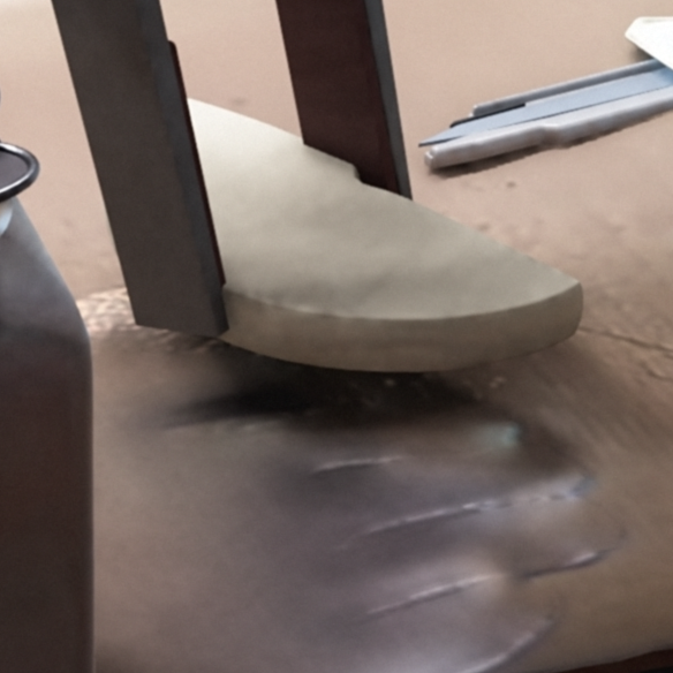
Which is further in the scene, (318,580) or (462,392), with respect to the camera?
(462,392)

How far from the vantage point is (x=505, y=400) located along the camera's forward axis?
540 millimetres

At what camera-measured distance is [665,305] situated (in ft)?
1.87

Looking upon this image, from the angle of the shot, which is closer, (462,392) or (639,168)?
(462,392)

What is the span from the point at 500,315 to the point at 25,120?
0.510 ft

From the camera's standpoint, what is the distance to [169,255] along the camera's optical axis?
1.691ft

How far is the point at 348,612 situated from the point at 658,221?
150 mm

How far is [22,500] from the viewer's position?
40.8cm

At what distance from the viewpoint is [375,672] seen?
1.550 feet

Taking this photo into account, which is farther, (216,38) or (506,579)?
(216,38)

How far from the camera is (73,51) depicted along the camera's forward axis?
506 mm

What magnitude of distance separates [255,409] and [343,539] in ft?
0.14

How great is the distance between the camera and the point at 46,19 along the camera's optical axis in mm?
668

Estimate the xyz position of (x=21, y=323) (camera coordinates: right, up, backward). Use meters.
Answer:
(-0.044, 0.002, -0.395)

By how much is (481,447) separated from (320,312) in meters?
0.04

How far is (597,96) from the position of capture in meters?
0.64

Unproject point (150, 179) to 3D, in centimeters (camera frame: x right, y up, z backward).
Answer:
(-3.3, 2.8, -50.9)
